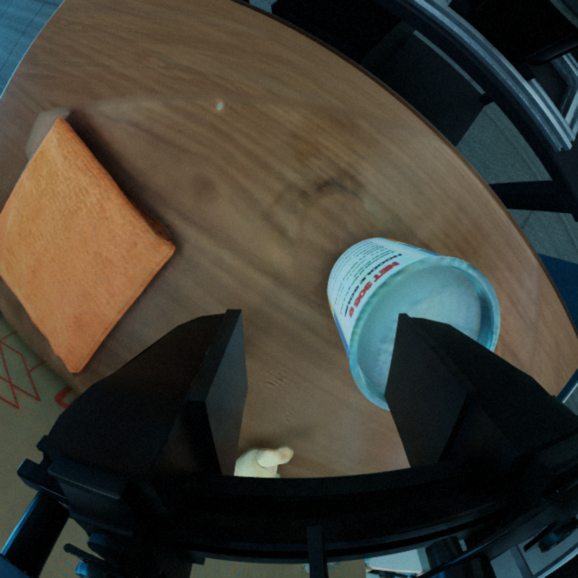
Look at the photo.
What's the camera's distance to the orange towel near x=108, y=250, in inches? Leave out the unit.
6.4

What's the camera's distance to the point at x=279, y=256, in inches? Leave out the unit.
6.7

What's the camera's distance to the point at x=313, y=149, in inches? Leave out the unit.
6.0

What's the camera's distance to the point at x=93, y=211, in inches? Leave out the unit.
6.1

What's the camera's distance to the point at x=283, y=203, in inches? Leave out the unit.
6.4

What's the camera's distance to the point at x=326, y=471, in inches? Leave out the unit.
8.5

Estimate how far from the lens the point at x=350, y=175 is. [inches] Leave out the unit.
6.1

